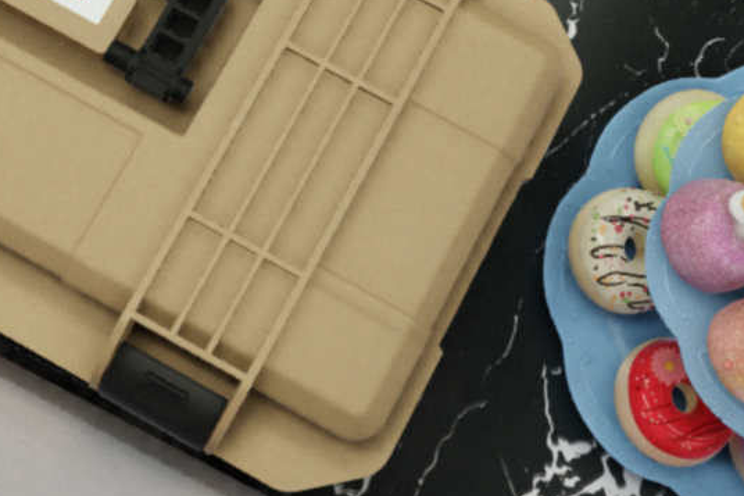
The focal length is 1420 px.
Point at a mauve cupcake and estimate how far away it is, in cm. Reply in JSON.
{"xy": [698, 217], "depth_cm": 67.8}
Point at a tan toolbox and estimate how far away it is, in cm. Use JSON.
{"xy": [53, 128], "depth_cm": 58.9}
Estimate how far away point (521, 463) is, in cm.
78.4
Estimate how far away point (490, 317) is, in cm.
79.8
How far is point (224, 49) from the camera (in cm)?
61.5
